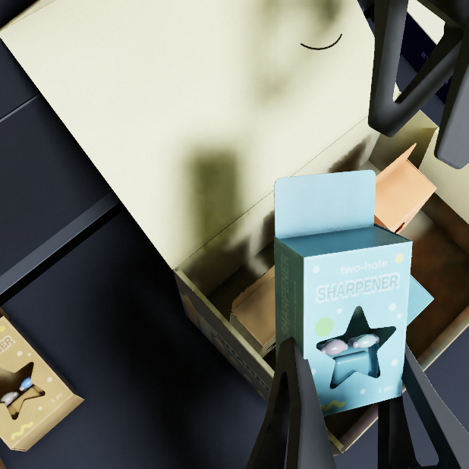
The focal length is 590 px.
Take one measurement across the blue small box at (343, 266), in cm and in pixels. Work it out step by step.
Physical size ≈ 10.6 cm
Opposite edges: (342, 172), (345, 410)
Size in the image = √((345 − 342)² + (410 − 172)²) = 238 px
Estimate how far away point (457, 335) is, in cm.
36.9
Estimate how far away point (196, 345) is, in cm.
45.0
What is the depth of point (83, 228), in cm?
47.0
